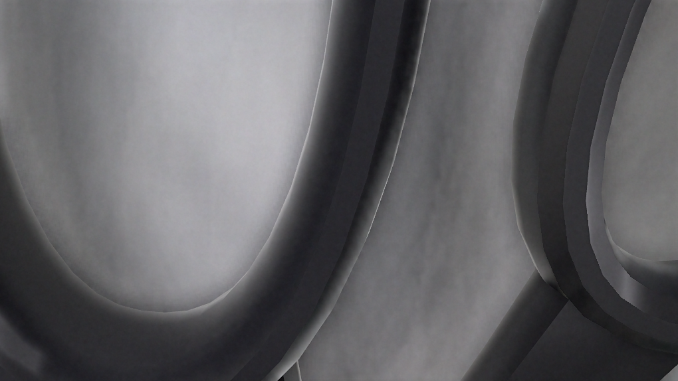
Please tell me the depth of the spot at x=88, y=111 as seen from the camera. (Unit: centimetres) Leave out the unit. 6.4
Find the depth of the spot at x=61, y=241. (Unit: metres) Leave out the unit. 0.069
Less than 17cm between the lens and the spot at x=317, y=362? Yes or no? yes
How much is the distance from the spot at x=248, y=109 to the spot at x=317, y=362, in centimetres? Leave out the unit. 2.8
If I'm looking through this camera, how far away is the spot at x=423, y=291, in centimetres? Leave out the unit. 7.2
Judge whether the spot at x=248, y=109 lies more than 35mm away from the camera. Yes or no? yes
